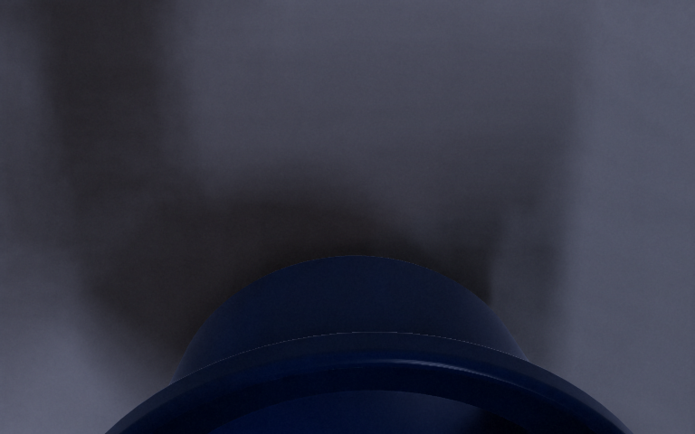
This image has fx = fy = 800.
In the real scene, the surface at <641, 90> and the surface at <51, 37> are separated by 4.0 inches, point to point.
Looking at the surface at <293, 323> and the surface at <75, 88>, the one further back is the surface at <75, 88>.
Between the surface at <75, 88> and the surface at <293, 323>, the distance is 2.5 inches.
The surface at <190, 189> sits 5.7 inches from the camera.
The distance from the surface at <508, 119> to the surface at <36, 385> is 4.1 inches.
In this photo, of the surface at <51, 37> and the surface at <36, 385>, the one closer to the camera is the surface at <51, 37>.
